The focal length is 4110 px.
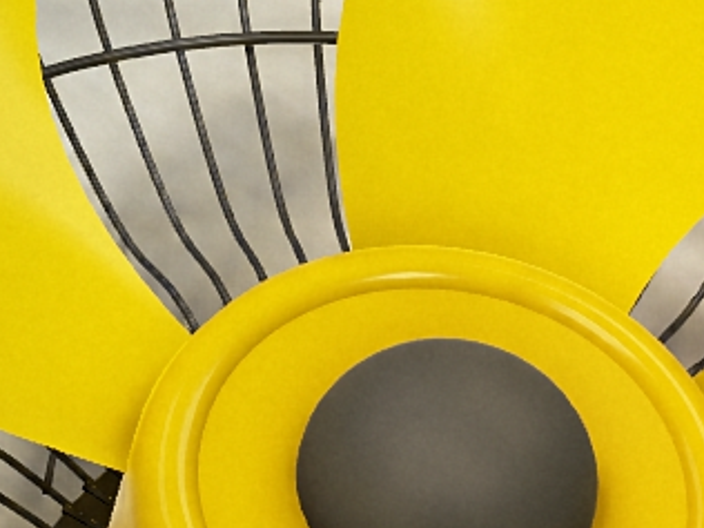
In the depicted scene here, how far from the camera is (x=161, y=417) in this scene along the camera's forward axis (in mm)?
502

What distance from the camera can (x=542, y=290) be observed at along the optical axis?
1.708 feet

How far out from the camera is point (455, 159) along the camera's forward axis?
54.6 centimetres

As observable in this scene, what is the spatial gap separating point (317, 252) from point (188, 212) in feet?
0.075

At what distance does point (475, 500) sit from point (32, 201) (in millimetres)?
88

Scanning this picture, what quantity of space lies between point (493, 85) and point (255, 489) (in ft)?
0.267

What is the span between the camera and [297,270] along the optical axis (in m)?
0.519

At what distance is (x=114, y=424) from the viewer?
1.698 feet

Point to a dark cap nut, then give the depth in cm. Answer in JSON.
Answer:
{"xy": [466, 486], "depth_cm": 48.5}

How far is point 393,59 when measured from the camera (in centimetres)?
54.7

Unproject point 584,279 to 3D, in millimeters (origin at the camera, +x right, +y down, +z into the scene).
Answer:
(31, 2, 549)

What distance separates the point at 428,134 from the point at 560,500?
73 mm

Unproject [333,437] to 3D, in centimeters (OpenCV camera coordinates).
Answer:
(-0.2, 2.1, 49.2)

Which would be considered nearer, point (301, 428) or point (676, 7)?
point (301, 428)

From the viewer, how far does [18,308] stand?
527 mm

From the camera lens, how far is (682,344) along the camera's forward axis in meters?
0.686

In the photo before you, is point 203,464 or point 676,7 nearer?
point 203,464
